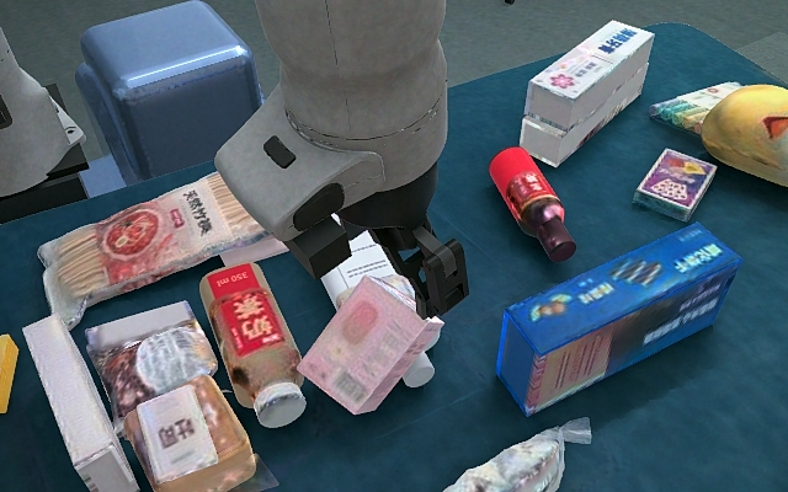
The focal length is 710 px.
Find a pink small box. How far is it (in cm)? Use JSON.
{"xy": [357, 337], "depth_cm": 57.5}
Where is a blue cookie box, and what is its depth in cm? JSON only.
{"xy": [564, 321], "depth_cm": 56.5}
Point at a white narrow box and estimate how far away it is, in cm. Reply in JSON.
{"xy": [78, 400], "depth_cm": 53.9}
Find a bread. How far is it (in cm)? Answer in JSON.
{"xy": [197, 431], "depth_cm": 53.9}
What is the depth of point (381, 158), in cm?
36.5
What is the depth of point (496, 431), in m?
0.596
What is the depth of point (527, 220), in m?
0.732
